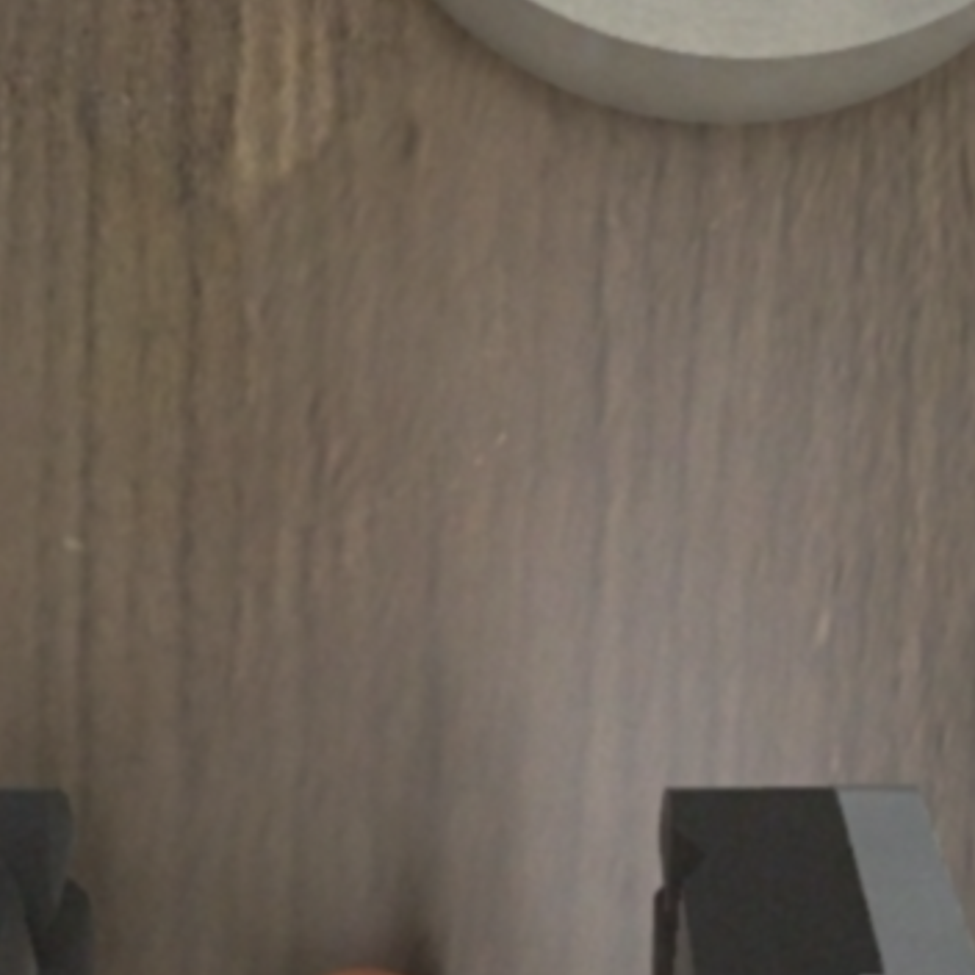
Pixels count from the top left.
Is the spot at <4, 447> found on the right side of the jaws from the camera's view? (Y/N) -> N
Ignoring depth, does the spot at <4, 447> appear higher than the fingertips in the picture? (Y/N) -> Y.
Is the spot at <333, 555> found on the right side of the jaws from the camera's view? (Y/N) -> N
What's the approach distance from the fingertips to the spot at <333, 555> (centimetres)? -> In the gripper's forward direction, the gap from the tips to the spot at <333, 555> measures 12.1 cm.
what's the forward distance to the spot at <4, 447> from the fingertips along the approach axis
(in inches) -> The gripper's remaining advance to be level with the spot at <4, 447> is 5.1 in.
